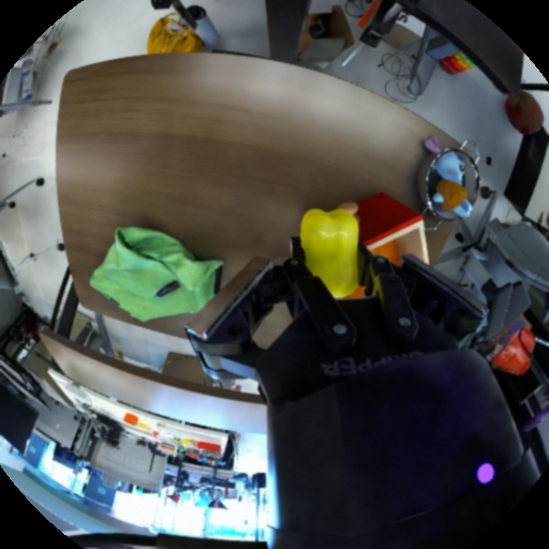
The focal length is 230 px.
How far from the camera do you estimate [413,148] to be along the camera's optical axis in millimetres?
221

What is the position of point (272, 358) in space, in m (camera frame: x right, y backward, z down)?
(-0.001, -0.074, 0.028)

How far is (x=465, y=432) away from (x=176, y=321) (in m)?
0.41

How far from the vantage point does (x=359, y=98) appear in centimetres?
19.4

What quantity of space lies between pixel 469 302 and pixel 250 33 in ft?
3.57

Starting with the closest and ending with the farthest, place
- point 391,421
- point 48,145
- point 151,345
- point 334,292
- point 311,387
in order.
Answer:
1. point 391,421
2. point 311,387
3. point 334,292
4. point 48,145
5. point 151,345

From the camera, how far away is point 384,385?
0.04 metres

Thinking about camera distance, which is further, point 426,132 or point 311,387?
point 426,132

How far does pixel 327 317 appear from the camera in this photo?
0.08m

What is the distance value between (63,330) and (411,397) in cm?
55.0

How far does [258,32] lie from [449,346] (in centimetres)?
109.8

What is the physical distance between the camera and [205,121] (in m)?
0.21

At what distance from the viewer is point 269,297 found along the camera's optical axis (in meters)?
0.12

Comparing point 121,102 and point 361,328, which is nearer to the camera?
point 361,328

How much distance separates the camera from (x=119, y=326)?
4.650 feet

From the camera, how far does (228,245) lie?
29.8 centimetres

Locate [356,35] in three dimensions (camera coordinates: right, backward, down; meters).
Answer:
(0.333, -0.528, -0.968)
